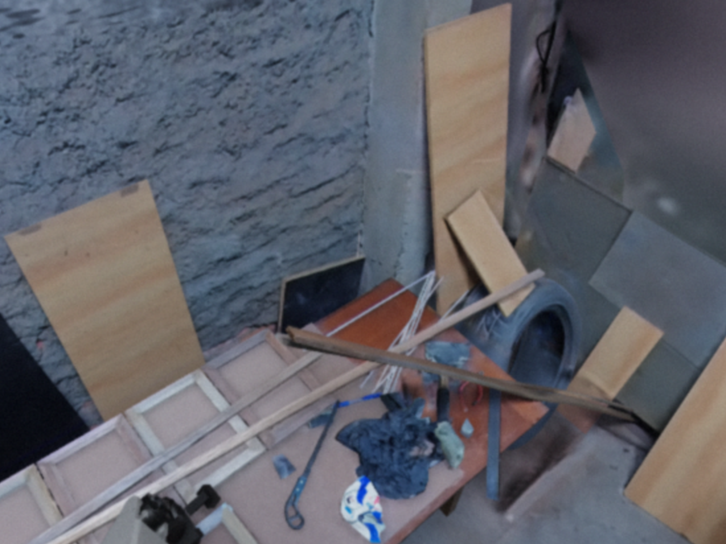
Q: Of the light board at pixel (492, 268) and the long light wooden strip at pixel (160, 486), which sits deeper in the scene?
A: light board
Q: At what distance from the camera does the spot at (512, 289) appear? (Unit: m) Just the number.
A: 1.82
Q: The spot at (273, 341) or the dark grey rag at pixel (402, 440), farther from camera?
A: spot at (273, 341)
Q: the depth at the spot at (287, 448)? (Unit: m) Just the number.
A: 1.43
